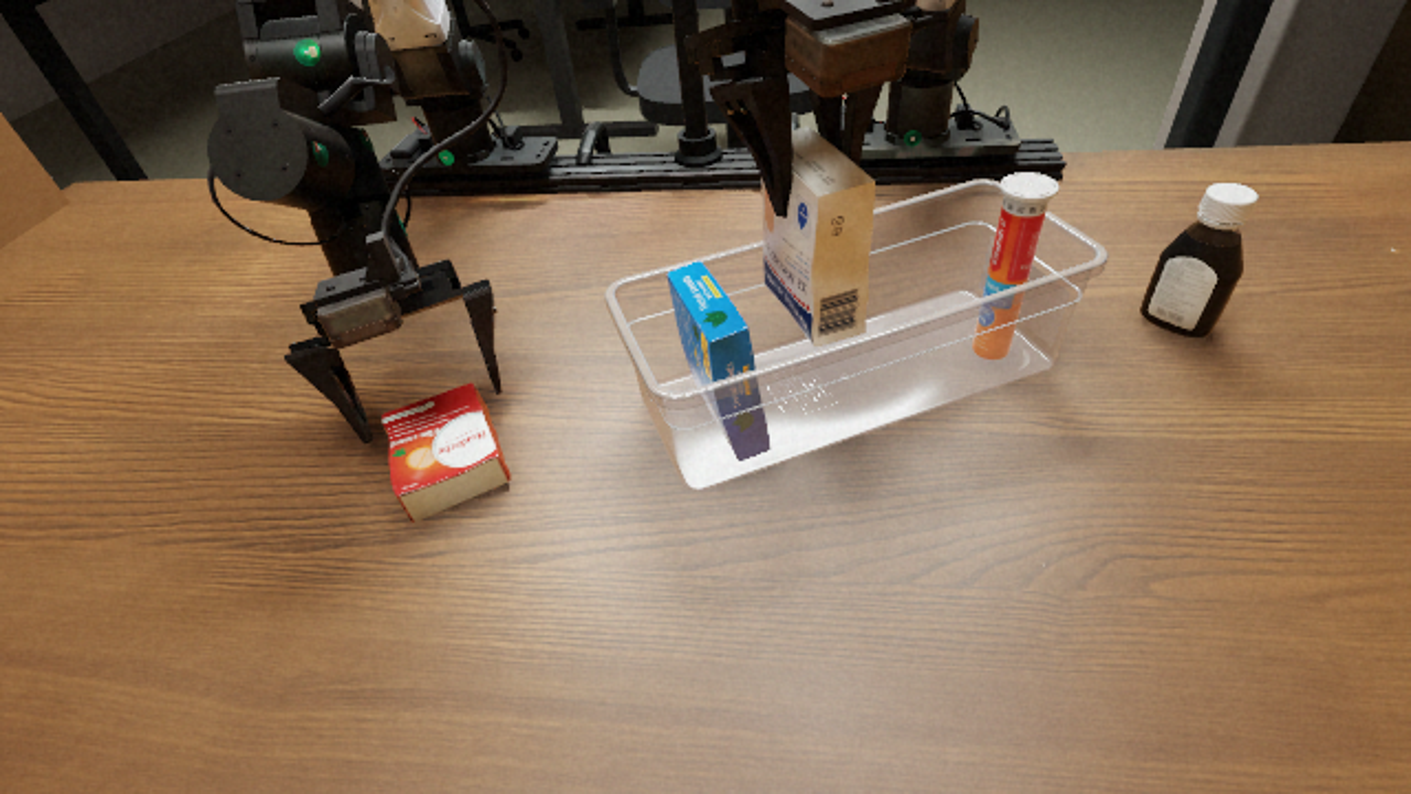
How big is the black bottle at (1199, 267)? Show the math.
Physical size ≈ 8.9 cm
Opposite edges: (1174, 332), (1218, 223)
Size in the image = √((1218 − 1174)² + (332 − 223)²) = 118 px
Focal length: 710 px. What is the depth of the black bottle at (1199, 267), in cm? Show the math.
Depth = focal length × physical size ÷ size in the image = 710 × 8.9 ÷ 118 = 53.6 cm
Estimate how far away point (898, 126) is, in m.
0.720
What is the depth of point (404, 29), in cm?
67.1
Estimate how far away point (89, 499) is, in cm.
52.1
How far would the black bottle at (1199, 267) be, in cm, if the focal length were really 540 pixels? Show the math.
Depth = focal length × physical size ÷ size in the image = 540 × 8.9 ÷ 118 = 40.7 cm
